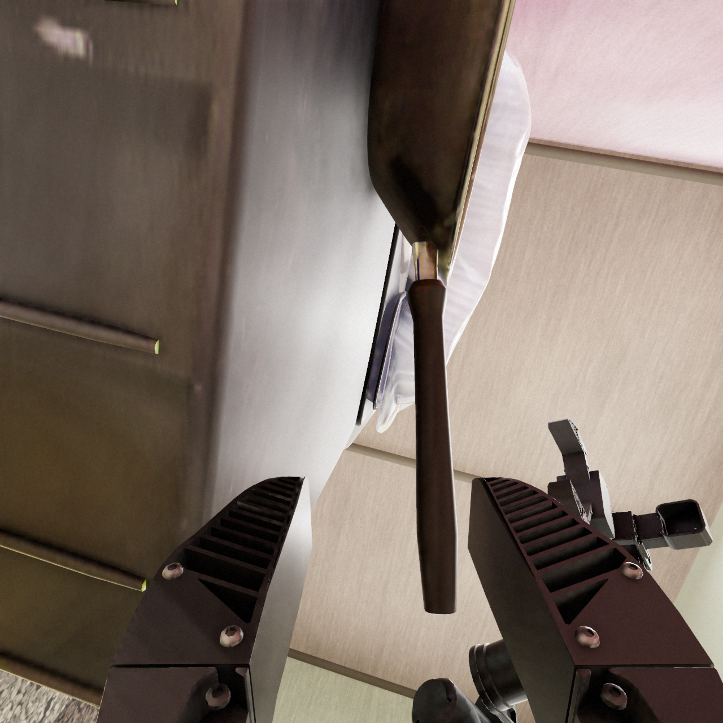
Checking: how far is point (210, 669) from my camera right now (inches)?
Around 3.0 inches.
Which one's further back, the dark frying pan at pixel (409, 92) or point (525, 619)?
The dark frying pan at pixel (409, 92).
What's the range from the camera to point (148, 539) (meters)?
Its depth is about 0.187 meters.
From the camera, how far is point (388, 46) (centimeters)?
Roughly 24.5 centimeters from the viewpoint.
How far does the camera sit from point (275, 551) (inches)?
Roughly 4.0 inches.
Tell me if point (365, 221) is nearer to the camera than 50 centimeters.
yep
